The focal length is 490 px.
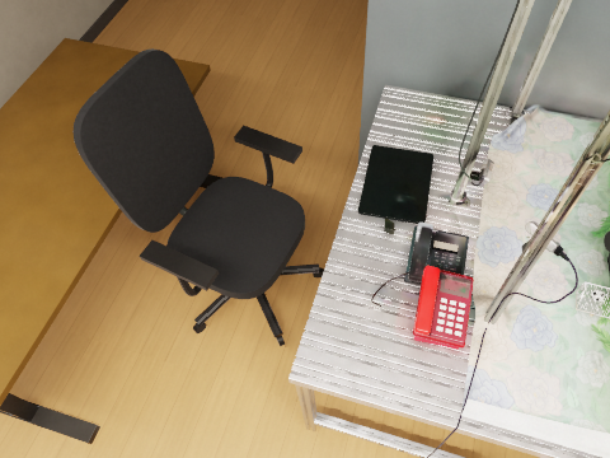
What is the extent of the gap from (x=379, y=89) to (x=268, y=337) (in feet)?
3.813

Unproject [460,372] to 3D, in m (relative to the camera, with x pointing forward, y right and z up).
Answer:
(1.299, 0.420, -0.386)

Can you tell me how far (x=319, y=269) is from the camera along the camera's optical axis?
7.455 feet

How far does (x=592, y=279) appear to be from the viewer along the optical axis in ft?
4.657

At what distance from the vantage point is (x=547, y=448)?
3.927ft

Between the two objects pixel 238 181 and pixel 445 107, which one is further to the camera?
pixel 238 181

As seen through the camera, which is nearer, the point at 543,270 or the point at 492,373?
the point at 492,373

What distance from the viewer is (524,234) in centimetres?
151.6

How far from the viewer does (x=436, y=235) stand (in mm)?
1465

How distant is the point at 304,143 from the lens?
9.104 feet

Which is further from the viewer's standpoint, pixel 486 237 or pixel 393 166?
pixel 393 166

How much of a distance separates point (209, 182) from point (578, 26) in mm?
1804

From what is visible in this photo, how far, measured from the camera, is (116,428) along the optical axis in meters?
1.994

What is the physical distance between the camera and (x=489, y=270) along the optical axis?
1.455 m

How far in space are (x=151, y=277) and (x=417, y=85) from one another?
1491mm

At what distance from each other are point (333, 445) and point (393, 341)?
2.538ft

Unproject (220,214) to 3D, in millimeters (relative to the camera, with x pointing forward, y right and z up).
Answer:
(1949, -335, 58)
